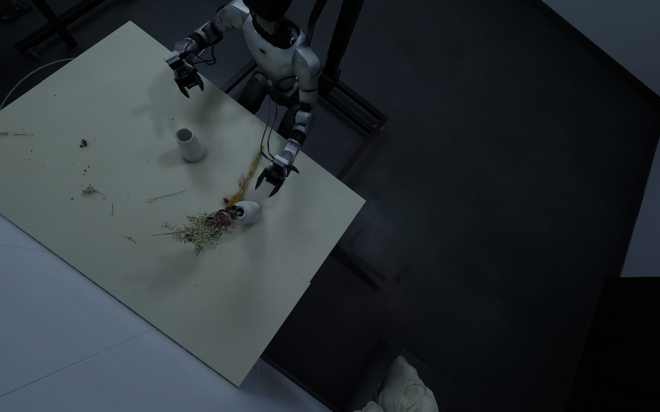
Is it point x=454, y=313 or point x=349, y=59 that's farther from the camera?
Point x=349, y=59.

Let me check the distance from the tall tapered white vase at x=189, y=141 to the flower bouquet at x=223, y=224. [mm]
339 millimeters.

I need to know which of the flower bouquet at x=223, y=224 and the tall tapered white vase at x=189, y=141 is farther from the camera.
The tall tapered white vase.

